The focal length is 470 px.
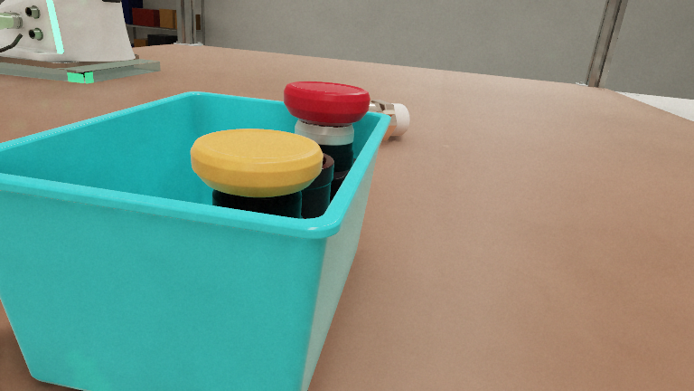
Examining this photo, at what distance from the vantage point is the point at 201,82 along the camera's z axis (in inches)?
29.49

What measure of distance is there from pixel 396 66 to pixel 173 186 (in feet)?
3.76

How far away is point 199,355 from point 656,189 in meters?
0.42

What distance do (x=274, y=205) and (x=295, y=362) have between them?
0.04 meters

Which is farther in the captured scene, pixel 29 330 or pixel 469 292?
pixel 469 292

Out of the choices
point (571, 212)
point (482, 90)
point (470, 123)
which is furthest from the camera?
point (482, 90)

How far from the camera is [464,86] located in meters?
1.00

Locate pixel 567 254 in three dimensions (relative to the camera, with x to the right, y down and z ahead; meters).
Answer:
(0.130, 0.035, 0.275)

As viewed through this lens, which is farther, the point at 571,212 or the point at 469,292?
the point at 571,212

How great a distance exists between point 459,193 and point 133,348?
0.895 feet

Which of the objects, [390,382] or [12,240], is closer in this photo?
[12,240]

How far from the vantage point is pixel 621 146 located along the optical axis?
570 millimetres

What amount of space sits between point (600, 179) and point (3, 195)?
17.48 inches

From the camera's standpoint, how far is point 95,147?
0.17 m

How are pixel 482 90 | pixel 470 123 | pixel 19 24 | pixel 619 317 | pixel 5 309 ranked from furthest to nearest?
pixel 482 90 > pixel 19 24 > pixel 470 123 > pixel 619 317 > pixel 5 309

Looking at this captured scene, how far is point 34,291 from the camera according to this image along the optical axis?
0.13 m

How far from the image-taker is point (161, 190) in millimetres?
220

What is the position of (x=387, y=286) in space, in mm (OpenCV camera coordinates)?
(19, 44, 225)

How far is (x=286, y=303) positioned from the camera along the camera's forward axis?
118 millimetres

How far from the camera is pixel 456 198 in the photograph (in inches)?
13.69

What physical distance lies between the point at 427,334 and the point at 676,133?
68.2 cm

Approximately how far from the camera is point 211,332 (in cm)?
12.7

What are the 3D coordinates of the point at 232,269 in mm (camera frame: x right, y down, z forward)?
(-28, 18, 116)
